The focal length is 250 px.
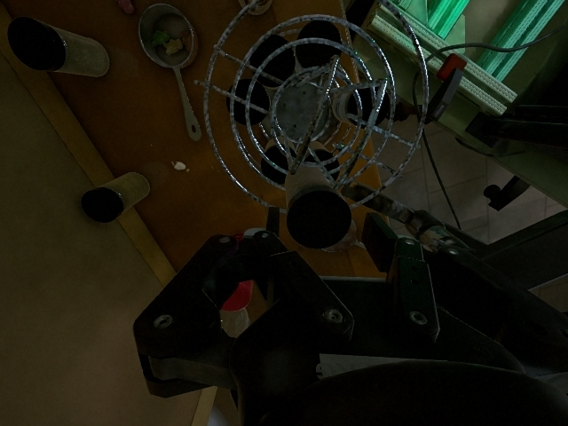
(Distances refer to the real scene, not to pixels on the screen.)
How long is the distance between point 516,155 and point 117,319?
736 mm

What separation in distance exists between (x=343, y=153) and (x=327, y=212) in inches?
2.68

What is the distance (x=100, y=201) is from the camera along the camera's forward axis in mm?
317

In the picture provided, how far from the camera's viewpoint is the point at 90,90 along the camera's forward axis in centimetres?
34.8

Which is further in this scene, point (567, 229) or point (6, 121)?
point (6, 121)

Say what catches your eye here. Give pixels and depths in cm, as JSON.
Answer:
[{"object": "spice bottle", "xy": [90, 57], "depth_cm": 30.0}, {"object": "spice jar", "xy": [125, 186], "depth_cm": 34.9}, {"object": "small measuring cup", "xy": [169, 21], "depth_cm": 31.7}, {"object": "metal spice rack", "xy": [298, 116], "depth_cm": 35.6}]

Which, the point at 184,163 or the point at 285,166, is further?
the point at 184,163

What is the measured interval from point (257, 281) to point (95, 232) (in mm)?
318

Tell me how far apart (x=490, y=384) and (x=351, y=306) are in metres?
0.050

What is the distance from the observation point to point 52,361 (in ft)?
0.830

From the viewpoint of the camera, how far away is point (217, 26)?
32.1cm

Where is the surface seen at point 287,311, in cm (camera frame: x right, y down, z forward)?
(0.1, 3.2, 8.3)

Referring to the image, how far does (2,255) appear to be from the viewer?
0.785ft

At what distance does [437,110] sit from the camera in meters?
0.390

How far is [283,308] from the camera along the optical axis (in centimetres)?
8.4

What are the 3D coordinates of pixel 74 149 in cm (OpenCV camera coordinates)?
(-28.1, -8.5, 34.1)

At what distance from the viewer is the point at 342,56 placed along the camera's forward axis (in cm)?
33.7

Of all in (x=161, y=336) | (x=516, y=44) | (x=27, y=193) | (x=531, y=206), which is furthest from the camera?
(x=531, y=206)
